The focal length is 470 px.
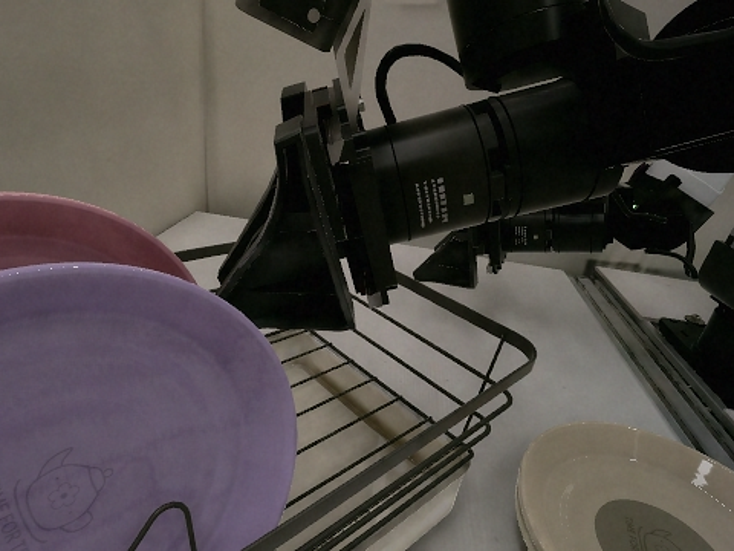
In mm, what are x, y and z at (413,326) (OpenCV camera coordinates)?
(58, 66, 614)

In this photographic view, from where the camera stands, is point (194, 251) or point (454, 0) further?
point (194, 251)

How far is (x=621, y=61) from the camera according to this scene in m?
0.169

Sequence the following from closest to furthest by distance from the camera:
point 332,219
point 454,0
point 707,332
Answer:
point 332,219
point 454,0
point 707,332

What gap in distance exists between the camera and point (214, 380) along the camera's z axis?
8.41 inches

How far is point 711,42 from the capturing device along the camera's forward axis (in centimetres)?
14.3

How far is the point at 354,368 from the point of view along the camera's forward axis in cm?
42.9

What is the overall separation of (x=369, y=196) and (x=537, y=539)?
0.256 metres

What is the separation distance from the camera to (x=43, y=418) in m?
0.169

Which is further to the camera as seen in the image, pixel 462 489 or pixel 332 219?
pixel 462 489

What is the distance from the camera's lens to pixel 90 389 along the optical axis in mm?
179

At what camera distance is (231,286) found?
227mm

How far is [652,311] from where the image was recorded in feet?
2.484

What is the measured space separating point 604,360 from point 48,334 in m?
0.609

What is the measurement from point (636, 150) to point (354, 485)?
16.3cm

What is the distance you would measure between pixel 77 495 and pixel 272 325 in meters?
0.110

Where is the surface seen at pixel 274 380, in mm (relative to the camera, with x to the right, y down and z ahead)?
(-44, 49, 217)

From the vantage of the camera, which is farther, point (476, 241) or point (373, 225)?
point (476, 241)

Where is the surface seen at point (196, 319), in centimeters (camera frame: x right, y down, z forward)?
(-7.1, 1.8, 19.0)

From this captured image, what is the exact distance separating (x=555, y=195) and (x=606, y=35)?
0.207 feet

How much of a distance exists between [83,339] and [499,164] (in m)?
0.187

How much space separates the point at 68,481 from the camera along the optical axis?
18.0 centimetres

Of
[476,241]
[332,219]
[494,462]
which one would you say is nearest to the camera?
[332,219]
